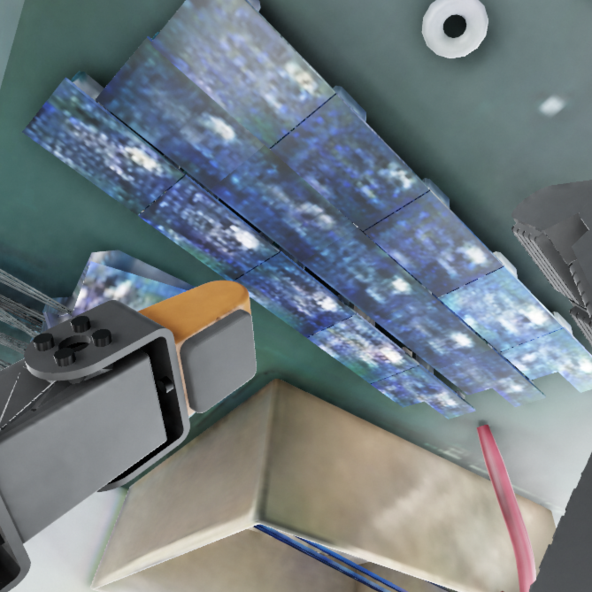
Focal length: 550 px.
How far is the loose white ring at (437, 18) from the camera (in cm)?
13.8
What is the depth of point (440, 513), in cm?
29.3
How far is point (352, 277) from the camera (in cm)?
19.8
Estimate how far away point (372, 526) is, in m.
0.26
